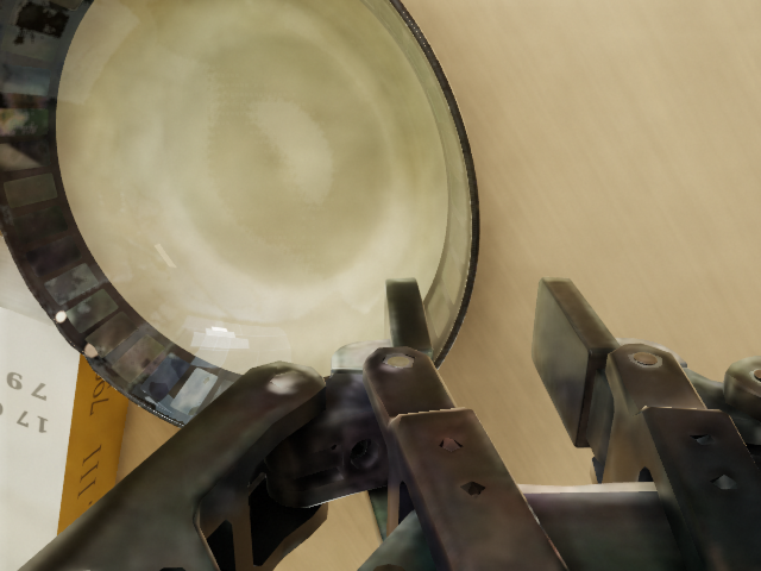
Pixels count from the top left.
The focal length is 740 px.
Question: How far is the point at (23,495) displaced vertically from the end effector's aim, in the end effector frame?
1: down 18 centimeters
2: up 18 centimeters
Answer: 1: down 18 centimeters

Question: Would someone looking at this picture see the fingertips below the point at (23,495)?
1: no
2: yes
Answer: 1: no

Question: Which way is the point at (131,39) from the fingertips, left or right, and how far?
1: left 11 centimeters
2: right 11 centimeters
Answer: 1: left 11 centimeters

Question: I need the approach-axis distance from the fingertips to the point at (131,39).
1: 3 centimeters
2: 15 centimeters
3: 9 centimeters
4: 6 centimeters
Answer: 2: 15 centimeters

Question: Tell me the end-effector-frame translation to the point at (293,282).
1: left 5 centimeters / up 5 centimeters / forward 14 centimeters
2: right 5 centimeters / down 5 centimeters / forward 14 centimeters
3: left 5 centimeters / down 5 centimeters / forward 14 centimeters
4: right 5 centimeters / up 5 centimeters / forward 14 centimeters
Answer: 3: left 5 centimeters / down 5 centimeters / forward 14 centimeters

